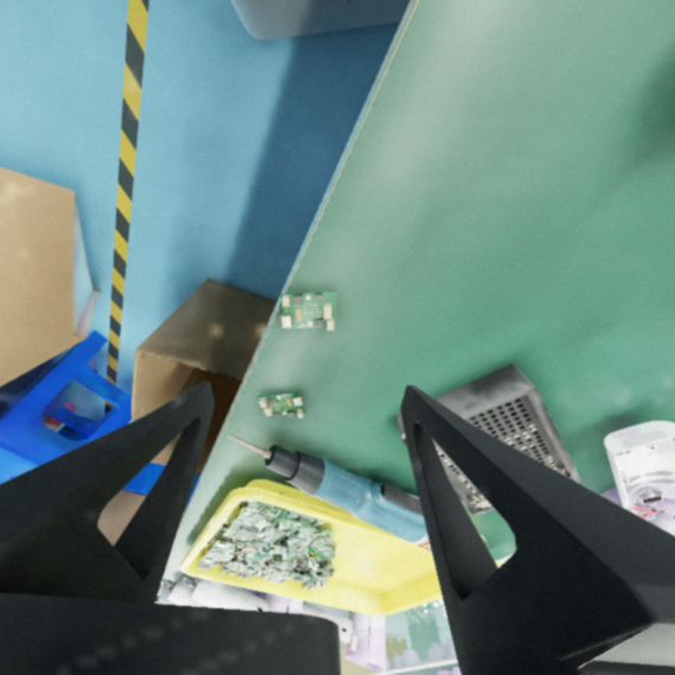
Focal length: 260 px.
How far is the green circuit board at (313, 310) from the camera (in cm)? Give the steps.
Actual size ~ 3.1 cm
Endpoints: (282, 310), (336, 310)
Apparent size = 336 - 282 = 54 px
Depth = focal length * actual size / apparent size = 260 * 3.1 / 54 = 14.9 cm
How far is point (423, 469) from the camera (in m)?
0.092
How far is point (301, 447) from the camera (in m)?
0.234
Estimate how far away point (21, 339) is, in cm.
67.4
